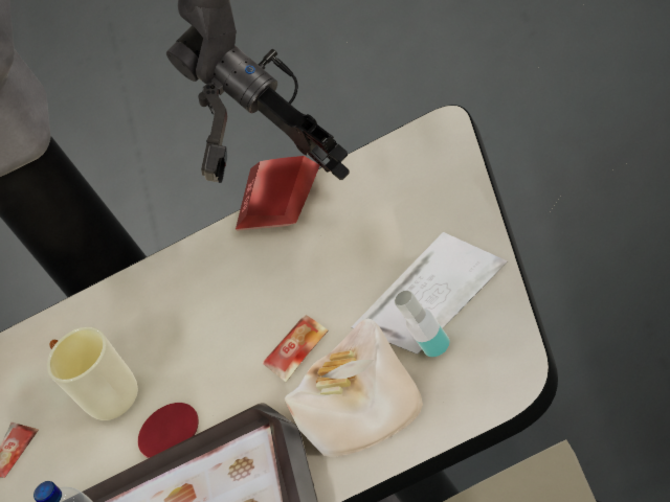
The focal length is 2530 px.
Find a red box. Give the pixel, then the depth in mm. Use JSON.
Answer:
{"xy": [265, 207], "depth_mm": 3488}

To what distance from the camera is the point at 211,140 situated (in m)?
3.396

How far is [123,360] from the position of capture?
11.149 feet

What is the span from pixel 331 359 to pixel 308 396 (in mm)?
72

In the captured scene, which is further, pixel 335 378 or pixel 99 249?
pixel 99 249

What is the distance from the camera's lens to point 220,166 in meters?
3.429

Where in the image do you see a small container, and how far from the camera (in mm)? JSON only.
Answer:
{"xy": [417, 326], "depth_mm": 3164}

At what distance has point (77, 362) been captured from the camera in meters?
3.416

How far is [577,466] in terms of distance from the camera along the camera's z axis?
3.378 metres

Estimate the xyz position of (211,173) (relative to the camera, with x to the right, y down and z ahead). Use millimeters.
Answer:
(-165, -104, 3386)

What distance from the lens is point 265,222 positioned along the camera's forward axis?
11.436 feet

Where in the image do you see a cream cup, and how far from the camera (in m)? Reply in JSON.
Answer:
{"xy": [94, 356], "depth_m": 3.420}

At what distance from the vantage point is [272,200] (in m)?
3.490

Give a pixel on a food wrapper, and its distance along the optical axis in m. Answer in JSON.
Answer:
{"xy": [372, 420], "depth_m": 3.155}

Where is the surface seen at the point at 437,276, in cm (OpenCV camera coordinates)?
(13.3, 3.3, 329.2)

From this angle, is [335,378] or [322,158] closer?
[335,378]

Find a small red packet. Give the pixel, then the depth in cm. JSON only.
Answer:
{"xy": [290, 352], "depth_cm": 331.7}

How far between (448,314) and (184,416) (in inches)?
15.08

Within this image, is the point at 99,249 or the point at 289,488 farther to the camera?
the point at 99,249

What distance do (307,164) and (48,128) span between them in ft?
1.189

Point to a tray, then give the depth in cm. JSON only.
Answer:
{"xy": [294, 481], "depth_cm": 315.2}

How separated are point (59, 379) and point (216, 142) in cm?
37.9

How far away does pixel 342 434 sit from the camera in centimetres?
316.0
